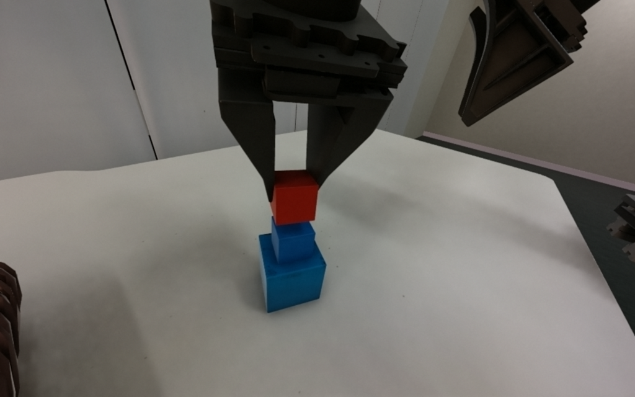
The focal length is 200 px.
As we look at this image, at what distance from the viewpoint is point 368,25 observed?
0.306 feet

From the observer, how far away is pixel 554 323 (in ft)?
0.678

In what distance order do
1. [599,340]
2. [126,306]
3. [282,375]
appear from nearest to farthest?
1. [282,375]
2. [126,306]
3. [599,340]

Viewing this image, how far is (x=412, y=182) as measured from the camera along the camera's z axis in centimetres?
45.7

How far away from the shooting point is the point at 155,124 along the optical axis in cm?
40.4

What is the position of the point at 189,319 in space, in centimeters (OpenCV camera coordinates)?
(-10.6, 10.1, 17.0)

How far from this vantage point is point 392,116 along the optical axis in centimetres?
128.6

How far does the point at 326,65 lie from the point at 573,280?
15.87 inches

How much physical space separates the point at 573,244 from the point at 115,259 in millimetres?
629

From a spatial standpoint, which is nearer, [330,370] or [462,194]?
[330,370]

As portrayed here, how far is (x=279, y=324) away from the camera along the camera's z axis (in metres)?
0.175

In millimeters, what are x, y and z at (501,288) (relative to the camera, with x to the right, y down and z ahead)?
(213, 104, 236)

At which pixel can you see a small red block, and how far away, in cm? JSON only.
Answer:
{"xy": [298, 190], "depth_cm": 13.2}

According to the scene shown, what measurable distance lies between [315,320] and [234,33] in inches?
7.89

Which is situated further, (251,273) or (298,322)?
(251,273)

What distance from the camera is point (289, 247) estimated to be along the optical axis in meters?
0.158

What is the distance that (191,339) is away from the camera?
0.519 feet

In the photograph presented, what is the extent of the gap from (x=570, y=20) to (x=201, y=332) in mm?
395
